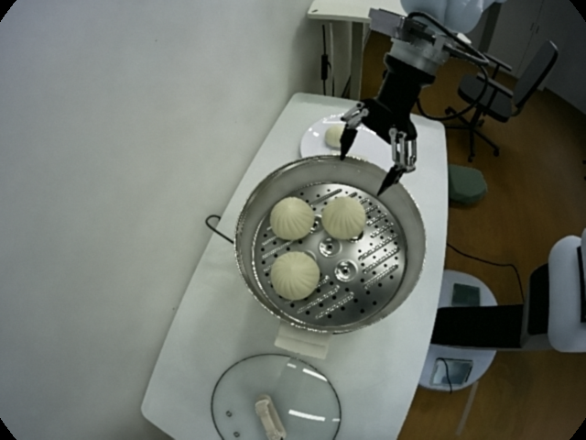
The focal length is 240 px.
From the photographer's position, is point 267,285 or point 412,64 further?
point 267,285

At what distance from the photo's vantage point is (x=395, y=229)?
0.420 meters

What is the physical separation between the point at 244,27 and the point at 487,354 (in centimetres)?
158.1

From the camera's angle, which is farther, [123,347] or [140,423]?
[140,423]

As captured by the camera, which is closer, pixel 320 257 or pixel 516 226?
pixel 320 257

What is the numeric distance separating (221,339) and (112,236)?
32.5 centimetres

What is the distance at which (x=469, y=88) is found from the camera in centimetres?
125.4

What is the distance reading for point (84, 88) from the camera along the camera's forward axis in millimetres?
208

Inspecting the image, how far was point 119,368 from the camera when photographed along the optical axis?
0.363 metres

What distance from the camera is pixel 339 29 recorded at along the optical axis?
1.267 metres

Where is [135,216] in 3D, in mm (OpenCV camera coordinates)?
(-282, -6, 375)

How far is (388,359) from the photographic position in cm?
43.2

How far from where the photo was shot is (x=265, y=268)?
1.354ft

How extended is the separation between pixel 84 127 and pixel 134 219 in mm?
189

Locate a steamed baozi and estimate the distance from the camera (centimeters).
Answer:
(293, 226), 40.1 centimeters

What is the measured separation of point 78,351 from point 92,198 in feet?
0.902

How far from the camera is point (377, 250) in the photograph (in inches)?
15.93

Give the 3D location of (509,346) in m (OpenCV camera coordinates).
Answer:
(0.779, 0.453, 0.543)
